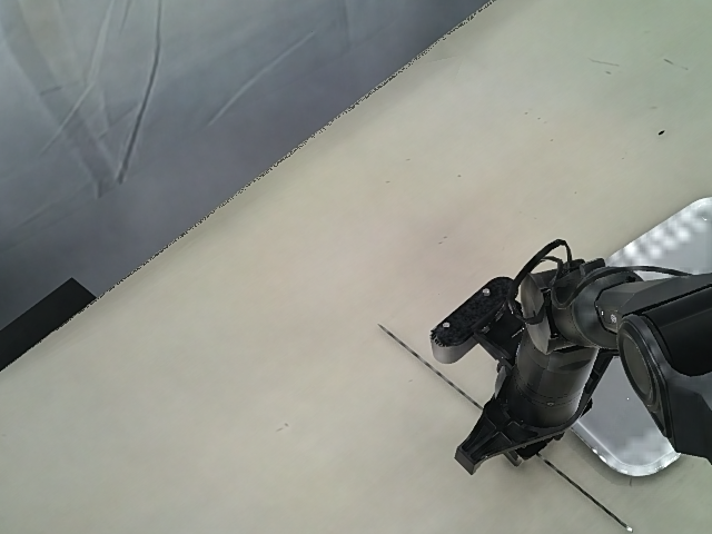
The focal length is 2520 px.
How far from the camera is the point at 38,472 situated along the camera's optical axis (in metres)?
2.056

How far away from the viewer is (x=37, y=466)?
2060 millimetres

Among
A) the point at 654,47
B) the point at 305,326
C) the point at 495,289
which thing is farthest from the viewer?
the point at 654,47

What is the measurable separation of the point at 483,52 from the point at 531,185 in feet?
0.561

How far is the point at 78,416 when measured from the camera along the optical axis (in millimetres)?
2089

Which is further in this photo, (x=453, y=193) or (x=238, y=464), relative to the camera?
(x=453, y=193)

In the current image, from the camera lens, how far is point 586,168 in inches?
87.12

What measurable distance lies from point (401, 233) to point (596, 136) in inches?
7.94

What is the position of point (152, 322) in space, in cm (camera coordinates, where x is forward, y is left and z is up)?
(214.7, 17.3, -4.7)

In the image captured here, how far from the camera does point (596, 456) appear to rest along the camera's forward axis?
2.013 metres

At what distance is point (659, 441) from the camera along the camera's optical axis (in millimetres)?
2012

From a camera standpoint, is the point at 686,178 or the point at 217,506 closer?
the point at 217,506

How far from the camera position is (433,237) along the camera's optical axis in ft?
7.147

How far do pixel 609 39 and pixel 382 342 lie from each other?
1.310ft

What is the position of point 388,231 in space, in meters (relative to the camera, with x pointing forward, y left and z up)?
(2.187, -0.028, 0.030)

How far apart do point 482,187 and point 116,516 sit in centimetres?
44.8

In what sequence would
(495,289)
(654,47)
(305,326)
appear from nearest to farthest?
(495,289)
(305,326)
(654,47)

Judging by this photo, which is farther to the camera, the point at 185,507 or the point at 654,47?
the point at 654,47

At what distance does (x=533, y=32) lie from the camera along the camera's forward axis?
2.328 meters

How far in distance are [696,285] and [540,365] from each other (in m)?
0.274

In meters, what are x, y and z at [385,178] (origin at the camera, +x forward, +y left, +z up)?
(2.228, -0.026, 0.078)

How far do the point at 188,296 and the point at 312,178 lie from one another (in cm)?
16.5

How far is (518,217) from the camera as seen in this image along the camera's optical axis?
2184 mm
